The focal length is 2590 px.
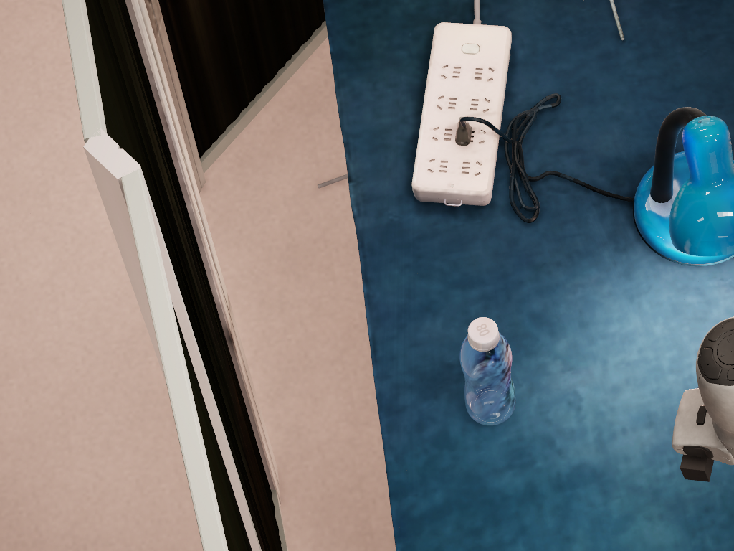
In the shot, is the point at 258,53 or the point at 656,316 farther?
the point at 258,53

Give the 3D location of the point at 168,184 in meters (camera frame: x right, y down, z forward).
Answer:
(-0.197, -0.091, 2.566)

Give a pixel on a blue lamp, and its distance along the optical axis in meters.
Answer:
[691, 212], 2.619 meters

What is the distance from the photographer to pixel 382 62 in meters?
3.00

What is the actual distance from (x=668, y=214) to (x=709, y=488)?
0.32 metres

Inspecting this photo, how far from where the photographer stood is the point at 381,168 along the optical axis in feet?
9.61

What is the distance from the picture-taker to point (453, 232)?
2.88 meters

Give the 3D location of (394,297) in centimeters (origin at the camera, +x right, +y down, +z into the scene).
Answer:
(3.0, 2.4, 284.7)

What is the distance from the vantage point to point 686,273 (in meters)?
2.83

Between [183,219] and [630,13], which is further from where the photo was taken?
[630,13]

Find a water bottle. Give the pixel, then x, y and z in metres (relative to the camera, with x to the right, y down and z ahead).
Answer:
[494,387], at (0.132, 0.116, 2.680)

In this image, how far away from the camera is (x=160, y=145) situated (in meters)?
2.56

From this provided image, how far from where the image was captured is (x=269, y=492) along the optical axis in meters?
3.43

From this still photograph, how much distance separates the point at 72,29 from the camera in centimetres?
180.9

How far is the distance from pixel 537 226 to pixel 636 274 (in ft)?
0.41

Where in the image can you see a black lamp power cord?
(515,161)

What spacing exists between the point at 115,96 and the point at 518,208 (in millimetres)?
910

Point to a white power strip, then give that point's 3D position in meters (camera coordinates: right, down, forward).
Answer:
[483,59], at (0.133, -0.247, 2.953)

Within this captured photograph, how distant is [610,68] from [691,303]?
0.32 metres

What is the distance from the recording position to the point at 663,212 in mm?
2838

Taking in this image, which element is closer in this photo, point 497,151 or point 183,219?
point 183,219

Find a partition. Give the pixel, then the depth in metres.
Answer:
(180, 82), 3.593 metres
